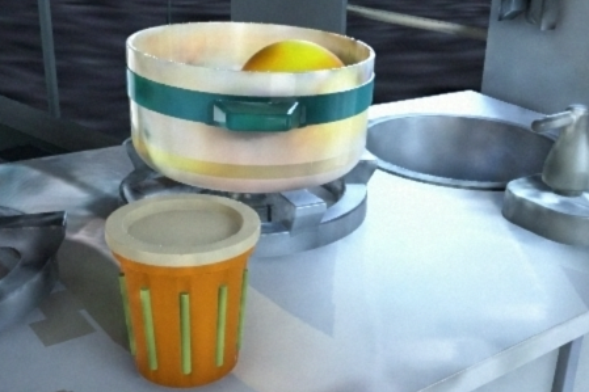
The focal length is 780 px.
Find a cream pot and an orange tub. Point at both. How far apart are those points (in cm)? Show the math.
Cream pot: pixel (311, 125), depth ≈ 35.2 cm
Orange tub: pixel (177, 331), depth ≈ 25.6 cm
Offset across the image ≈ 8.6 cm
Depth offset = 35.2 − 25.6 = 9.6 cm
Total distance = √(offset across the image² + depth offset²) = √(8.6² + 9.6²) = 12.9 cm
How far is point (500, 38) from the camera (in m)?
0.659
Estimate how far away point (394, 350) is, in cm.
29.9
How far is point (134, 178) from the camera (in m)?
0.415
